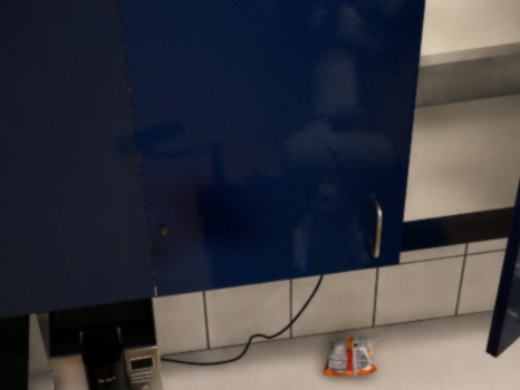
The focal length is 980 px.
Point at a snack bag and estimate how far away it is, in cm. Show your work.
Position in the image: (360, 360)
Edge pixels: (328, 356), (371, 356)
Size in the image = 371 - 328 = 43 px
Physical size: about 9.9 cm
Depth = focal length * physical size / size in the image = 980 * 9.9 / 43 = 225.6 cm
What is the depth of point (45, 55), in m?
1.401
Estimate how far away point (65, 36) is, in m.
1.384
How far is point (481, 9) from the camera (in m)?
1.579
